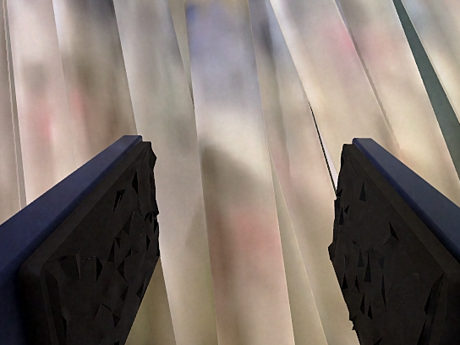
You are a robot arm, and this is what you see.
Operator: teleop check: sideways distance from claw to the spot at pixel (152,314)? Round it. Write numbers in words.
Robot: two centimetres to the left
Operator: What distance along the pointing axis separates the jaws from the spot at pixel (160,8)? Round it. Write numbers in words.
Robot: six centimetres
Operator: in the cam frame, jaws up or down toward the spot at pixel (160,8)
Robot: up
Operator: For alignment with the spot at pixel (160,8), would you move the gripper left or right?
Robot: left
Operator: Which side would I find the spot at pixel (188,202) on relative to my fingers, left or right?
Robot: left
